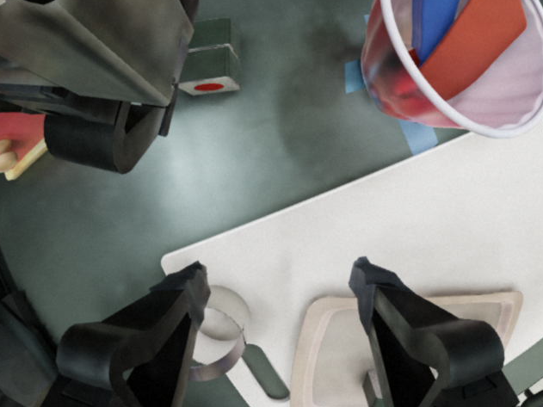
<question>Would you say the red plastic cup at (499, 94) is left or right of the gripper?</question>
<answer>The red plastic cup at (499, 94) is positioned to the gripper's right.</answer>
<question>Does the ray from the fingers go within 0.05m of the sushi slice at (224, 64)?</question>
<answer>no</answer>
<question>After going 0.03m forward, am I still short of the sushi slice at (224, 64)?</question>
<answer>yes</answer>
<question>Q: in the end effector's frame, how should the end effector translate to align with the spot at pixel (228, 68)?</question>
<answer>The lateral and vertical move bringing the gripper in line with the spot at pixel (228, 68) is 0.032m to the left and 0.094m up.</answer>
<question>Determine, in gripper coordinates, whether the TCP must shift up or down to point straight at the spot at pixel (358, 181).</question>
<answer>In the gripper's own frame, the vertical direction toward the spot at pixel (358, 181) is up.</answer>
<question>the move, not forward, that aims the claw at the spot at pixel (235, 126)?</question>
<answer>The horizontal and vertical correction to target the spot at pixel (235, 126) is 0.034m to the left and 0.055m up.</answer>
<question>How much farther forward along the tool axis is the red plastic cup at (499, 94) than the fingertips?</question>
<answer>Looking down the gripper's axis, the fingertips are behind the red plastic cup at (499, 94) by 0.027m.</answer>
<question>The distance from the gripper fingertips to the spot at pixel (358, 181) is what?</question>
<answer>The gap between the jaw tips and the spot at pixel (358, 181) is about 0.098m.</answer>
